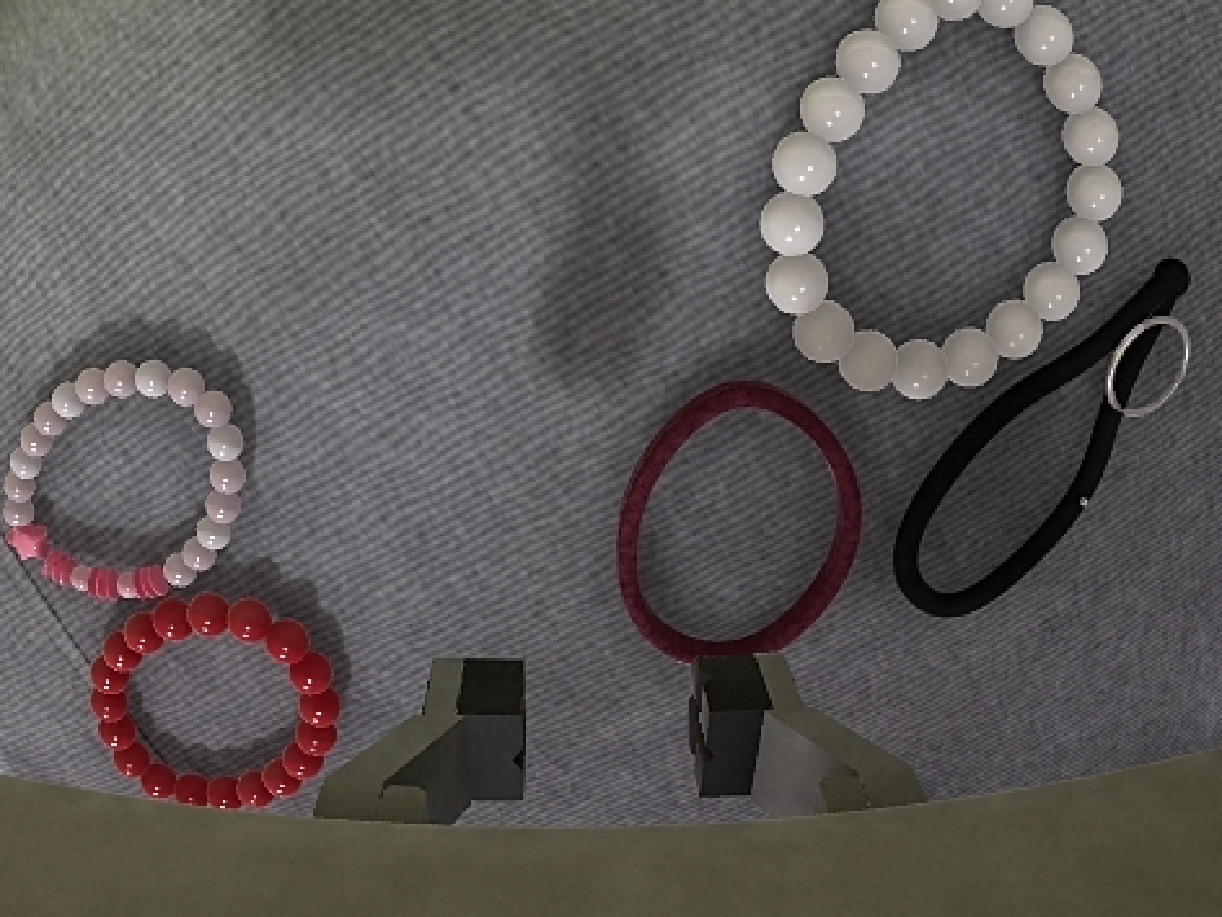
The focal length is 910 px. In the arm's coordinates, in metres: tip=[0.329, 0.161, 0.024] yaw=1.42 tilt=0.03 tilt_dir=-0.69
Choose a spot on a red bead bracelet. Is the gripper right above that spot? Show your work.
Red bead bracelet: at (317, 677)
Going straight down, the gripper lands at: (600, 573)
Error right in the picture ≈ -0.058 m
Error up in the picture ≈ -0.022 m
Picture right, in the arm's axes = (cos(yaw), sin(yaw)) = (cos(1.42), sin(1.42)) = (0.150, 0.989)
Picture up, in the arm's axes = (-sin(yaw), cos(yaw)) = (-0.989, 0.150)
Move = error right × picture right + error up × picture up = -0.058 × (0.150, 0.989) + (-0.022) × (-0.989, 0.150) = (0.013, -0.061) m
Target = tip + move = (0.329, 0.161) + (0.013, -0.061) = (0.342, 0.100) m
Distance to move = √(0.013² + (-0.061)²) = 0.062 m
Lined up (within 0.02 m)? 0.062 ≥ 0.02, so no
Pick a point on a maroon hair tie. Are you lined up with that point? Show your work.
Maroon hair tie: at (728, 389)
Going straight down, the gripper lands at: (600, 573)
Error right in the picture ≈ 0.022 m
Error up in the picture ≈ 0.041 m
Picture right, in the arm's axes = (cos(yaw), sin(yaw)) = (cos(1.42), sin(1.42)) = (0.150, 0.989)
Picture up, in the arm's axes = (-sin(yaw), cos(yaw)) = (-0.989, 0.150)
Move = error right × picture right + error up × picture up = 0.022 × (0.150, 0.989) + 0.041 × (-0.989, 0.150) = (-0.037, 0.028) m
Target = tip + move = (0.329, 0.161) + (-0.037, 0.028) = (0.292, 0.189) m
Distance to move = √((-0.037)² + 0.028²) = 0.046 m
Lined up (within 0.02 m)? 0.046 ≥ 0.02, so no
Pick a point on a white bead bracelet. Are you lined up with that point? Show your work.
White bead bracelet: at (1080, 255)
Going straight down, the gripper lands at: (600, 573)
Error right in the picture ≈ 0.087 m
Error up in the picture ≈ 0.069 m
Picture right, in the arm's axes = (cos(yaw), sin(yaw)) = (cos(1.42), sin(1.42)) = (0.150, 0.989)
Picture up, in the arm's axes = (-sin(yaw), cos(yaw)) = (-0.989, 0.150)
Move = error right × picture right + error up × picture up = 0.087 × (0.150, 0.989) + 0.069 × (-0.989, 0.150) = (-0.055, 0.096) m
Target = tip + move = (0.329, 0.161) + (-0.055, 0.096) = (0.274, 0.257) m
Distance to move = √((-0.055)² + 0.096²) = 0.111 m
Lined up (within 0.02 m)? 0.111 ≥ 0.02, so no
